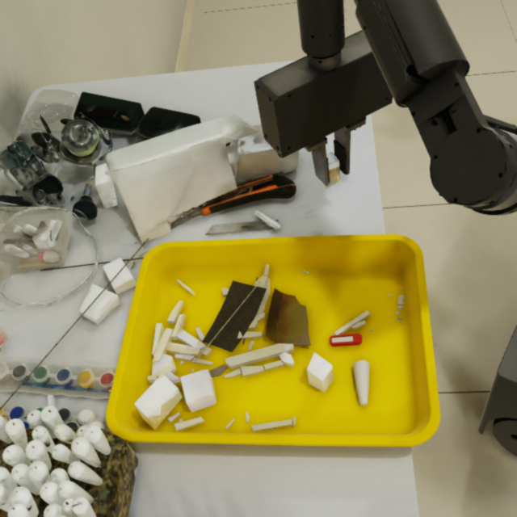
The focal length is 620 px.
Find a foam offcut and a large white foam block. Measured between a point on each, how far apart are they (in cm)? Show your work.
Foam offcut: pixel (170, 365), depth: about 74.5 cm
Large white foam block: pixel (148, 168), depth: about 87.3 cm
Offset in the image plane: about 25.9 cm
Depth offset = 87.3 - 74.5 = 12.8 cm
Distance = sqrt(offset in the image plane^2 + depth offset^2) = sqrt(25.9^2 + 12.8^2) = 28.9 cm
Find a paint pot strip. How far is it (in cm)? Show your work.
Location: (82, 379)
Edges: (65, 395), (68, 361)
Size in the image = sqrt((68 - 65)^2 + (395 - 361)^2) = 34 px
Physical size: about 4.2 cm
Depth = focal length * physical size / size in the image = 620 * 4.2 / 34 = 76.6 cm
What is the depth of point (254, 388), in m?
0.719
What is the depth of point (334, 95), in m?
0.694
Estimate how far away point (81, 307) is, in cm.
81.3
